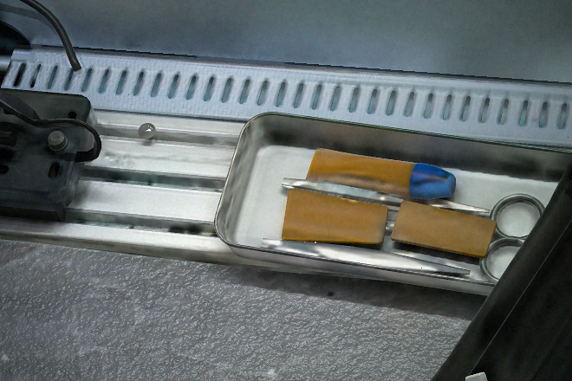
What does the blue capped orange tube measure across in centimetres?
1.9 centimetres
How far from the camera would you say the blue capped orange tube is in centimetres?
115.2 centimetres
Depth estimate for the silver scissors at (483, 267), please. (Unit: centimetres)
113.7 centimetres
